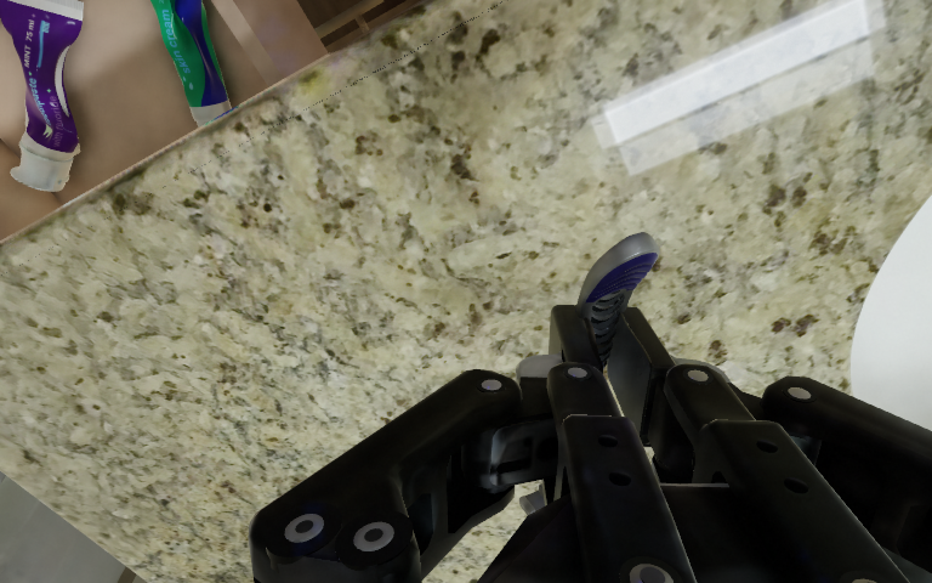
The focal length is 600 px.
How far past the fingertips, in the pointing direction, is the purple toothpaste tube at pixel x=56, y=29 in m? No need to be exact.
0.24 metres
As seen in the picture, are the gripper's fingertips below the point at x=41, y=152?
Yes
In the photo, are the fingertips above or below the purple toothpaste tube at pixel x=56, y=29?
Below
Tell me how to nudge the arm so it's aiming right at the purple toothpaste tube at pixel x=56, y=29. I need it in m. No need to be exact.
Left: 0.29 metres, then up: 0.09 metres
